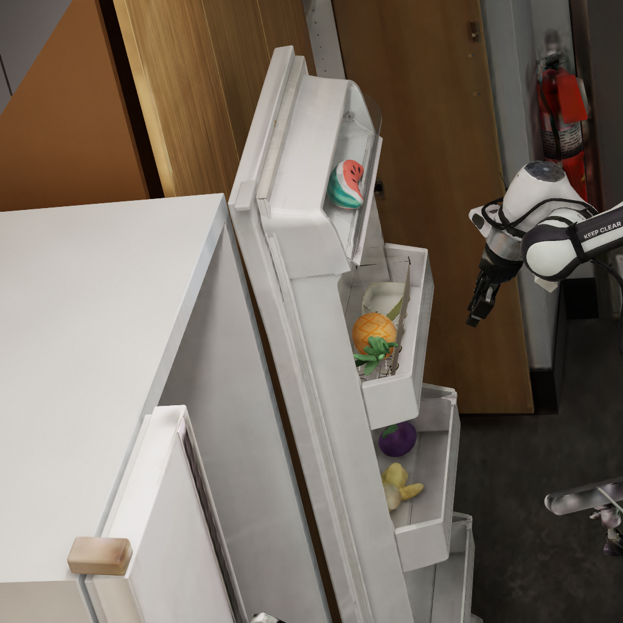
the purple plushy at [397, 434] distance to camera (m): 3.31
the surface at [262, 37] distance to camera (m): 3.31
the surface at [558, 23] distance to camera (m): 4.56
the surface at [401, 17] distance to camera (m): 4.00
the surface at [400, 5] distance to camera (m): 3.98
